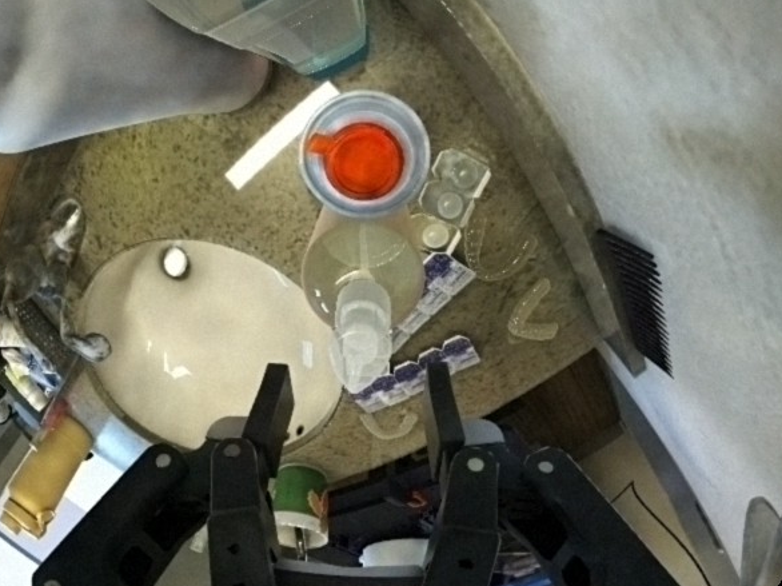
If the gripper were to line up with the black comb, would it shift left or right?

right

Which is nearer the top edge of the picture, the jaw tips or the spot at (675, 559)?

the jaw tips

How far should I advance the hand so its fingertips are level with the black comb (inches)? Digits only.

3

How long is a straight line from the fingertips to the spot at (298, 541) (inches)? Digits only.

18

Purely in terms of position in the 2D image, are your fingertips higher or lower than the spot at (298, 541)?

higher

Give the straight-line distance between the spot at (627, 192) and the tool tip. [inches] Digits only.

7

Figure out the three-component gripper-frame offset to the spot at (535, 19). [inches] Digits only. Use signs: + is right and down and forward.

3, -6, 3

